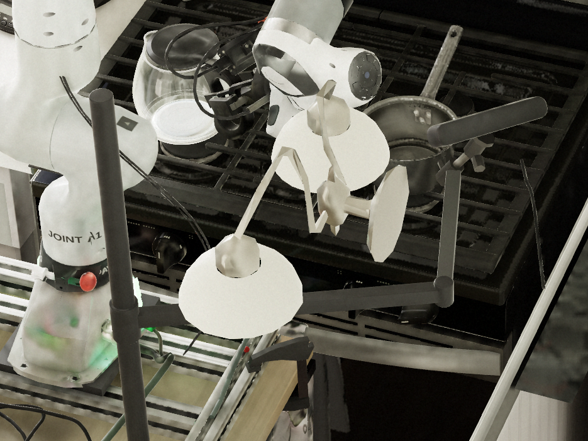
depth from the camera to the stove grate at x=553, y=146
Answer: 14.2 ft.
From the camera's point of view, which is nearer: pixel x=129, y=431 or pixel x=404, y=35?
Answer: Pixel x=129, y=431.
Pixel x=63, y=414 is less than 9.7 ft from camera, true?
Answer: No.
